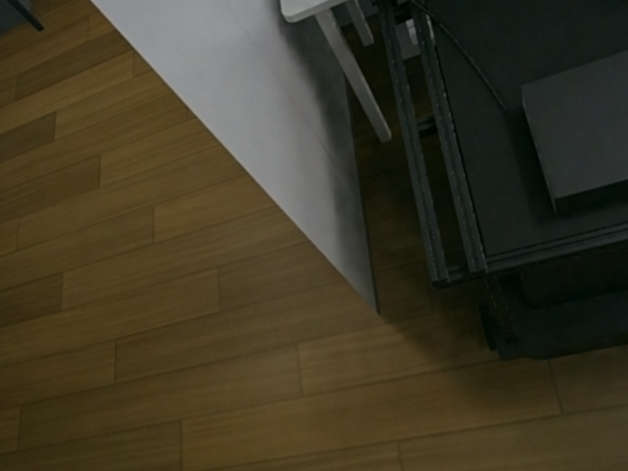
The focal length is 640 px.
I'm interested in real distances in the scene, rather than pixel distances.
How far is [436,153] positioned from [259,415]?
1.080 m

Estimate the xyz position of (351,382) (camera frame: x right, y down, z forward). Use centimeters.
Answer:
(12.0, 46.9, 203.0)

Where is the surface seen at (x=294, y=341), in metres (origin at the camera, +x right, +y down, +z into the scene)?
(-0.068, 0.363, 2.165)

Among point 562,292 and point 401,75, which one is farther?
point 562,292

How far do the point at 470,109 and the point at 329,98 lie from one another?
84.4cm

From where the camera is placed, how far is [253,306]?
2283 millimetres

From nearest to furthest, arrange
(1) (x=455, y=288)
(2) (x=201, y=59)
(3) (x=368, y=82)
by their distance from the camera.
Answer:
(2) (x=201, y=59)
(1) (x=455, y=288)
(3) (x=368, y=82)

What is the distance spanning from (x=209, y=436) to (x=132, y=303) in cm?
66.6

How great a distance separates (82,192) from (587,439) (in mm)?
2240

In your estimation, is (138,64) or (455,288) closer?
(455,288)

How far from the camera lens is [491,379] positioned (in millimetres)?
1881

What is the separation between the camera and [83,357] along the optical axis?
247.8 cm

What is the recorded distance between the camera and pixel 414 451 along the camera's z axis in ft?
6.137

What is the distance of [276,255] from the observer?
2.338 metres

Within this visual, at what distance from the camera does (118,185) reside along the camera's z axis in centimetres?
279.9

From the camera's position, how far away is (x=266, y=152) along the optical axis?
4.691ft

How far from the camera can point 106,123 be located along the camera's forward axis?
300.1cm
